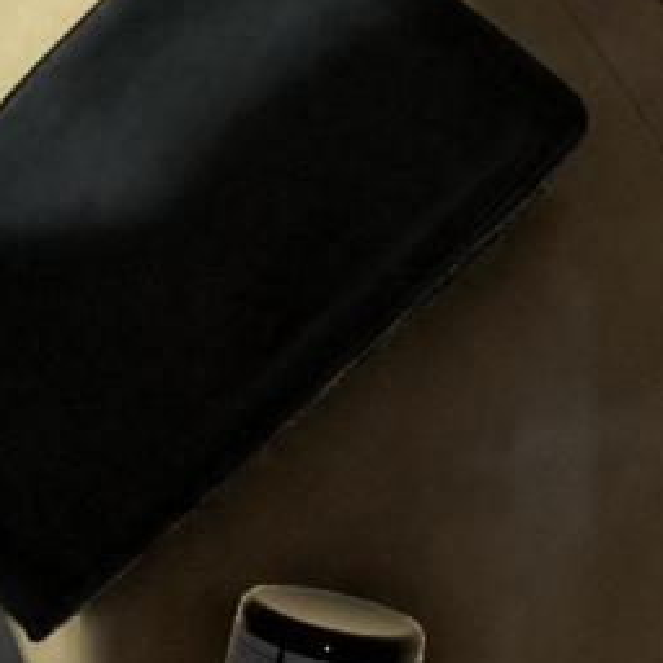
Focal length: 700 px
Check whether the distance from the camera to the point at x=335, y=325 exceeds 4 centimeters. yep
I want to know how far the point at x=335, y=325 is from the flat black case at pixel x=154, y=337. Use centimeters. around 2.4 centimeters
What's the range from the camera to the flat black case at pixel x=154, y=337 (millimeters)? around 88 millimeters
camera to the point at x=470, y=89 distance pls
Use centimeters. around 8.1 centimeters
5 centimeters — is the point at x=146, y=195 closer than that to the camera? nope
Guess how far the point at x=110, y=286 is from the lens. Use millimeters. around 91 millimeters
